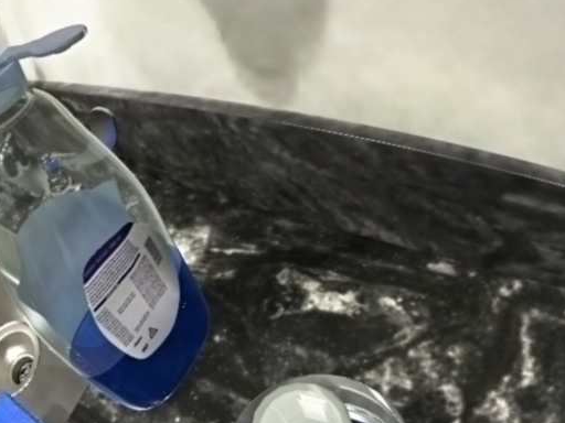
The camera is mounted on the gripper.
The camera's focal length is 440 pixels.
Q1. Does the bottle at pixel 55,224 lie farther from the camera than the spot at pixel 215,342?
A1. No.

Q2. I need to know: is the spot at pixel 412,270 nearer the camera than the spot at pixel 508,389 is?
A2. No.

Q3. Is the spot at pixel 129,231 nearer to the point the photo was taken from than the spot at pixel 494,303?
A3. Yes.

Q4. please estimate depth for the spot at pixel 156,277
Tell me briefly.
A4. About 9.7 inches from the camera.

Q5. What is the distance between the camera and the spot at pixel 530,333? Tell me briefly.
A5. About 10.6 inches from the camera.

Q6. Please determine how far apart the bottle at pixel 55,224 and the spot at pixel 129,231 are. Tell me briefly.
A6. roughly 1.9 inches

